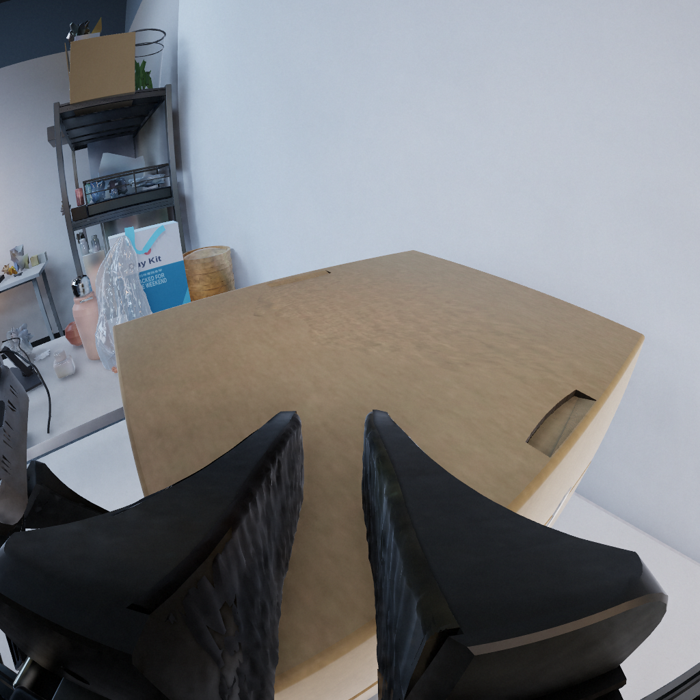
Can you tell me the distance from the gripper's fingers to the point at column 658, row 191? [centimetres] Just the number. 39.3
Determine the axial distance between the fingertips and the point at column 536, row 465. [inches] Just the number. 1.2
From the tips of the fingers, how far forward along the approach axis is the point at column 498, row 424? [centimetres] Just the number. 5.7
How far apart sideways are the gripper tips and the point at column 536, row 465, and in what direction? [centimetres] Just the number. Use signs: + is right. 7.9
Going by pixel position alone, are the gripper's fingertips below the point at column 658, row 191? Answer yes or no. Yes.
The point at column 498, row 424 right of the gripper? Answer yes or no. Yes.
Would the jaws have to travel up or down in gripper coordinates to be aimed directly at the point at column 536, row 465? down
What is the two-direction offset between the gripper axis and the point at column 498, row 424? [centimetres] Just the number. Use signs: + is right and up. 7.1, -2.9
